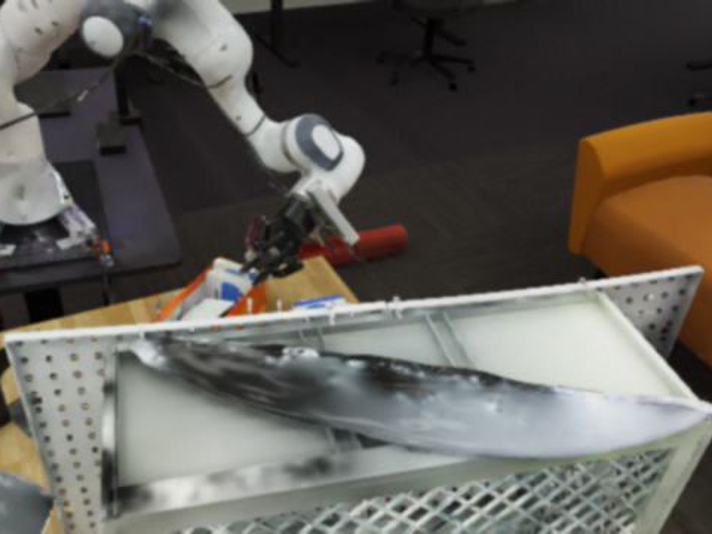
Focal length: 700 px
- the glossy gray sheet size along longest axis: 47.8 centimetres
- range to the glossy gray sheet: 65.3 centimetres
